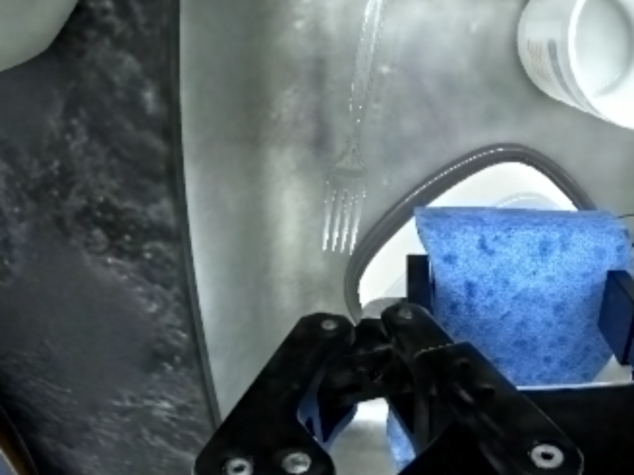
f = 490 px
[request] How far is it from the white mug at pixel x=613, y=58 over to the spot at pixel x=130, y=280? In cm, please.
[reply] 29.5
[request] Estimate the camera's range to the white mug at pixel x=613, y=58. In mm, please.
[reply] 251
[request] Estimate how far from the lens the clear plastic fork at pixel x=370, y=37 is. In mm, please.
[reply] 273
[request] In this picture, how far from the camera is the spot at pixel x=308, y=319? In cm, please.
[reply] 11.9
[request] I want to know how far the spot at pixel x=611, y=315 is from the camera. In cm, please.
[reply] 13.0
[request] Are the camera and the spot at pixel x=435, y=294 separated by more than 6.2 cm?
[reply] yep
